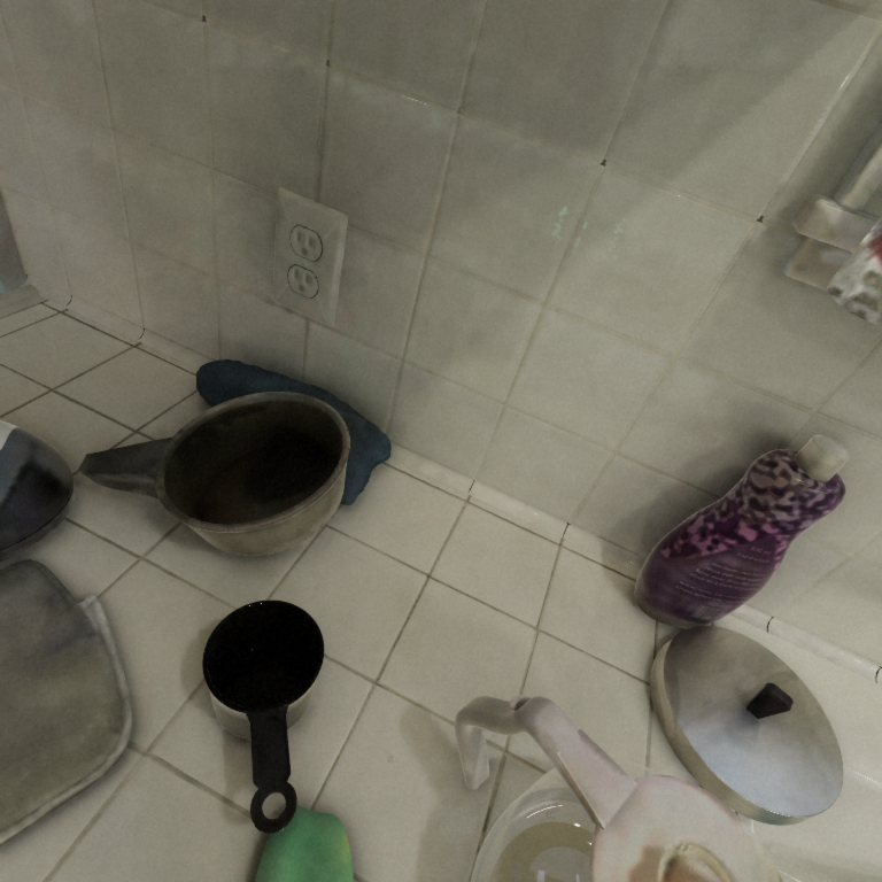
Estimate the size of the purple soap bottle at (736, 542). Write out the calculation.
Actual size ~ 22.9 cm
Opposite edges: (649, 616), (847, 450)
Size in the image = sqrt((847 - 649)**2 + (616 - 450)**2) = 258 px
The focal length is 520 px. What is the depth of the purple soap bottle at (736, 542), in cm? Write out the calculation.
Depth = focal length * actual size / size in the image = 520 * 22.9 / 258 = 46.2 cm
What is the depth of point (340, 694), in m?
0.401
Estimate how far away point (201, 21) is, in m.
0.420
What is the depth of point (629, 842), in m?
0.244
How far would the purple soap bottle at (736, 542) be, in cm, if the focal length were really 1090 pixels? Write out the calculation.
Depth = focal length * actual size / size in the image = 1090 * 22.9 / 258 = 96.7 cm
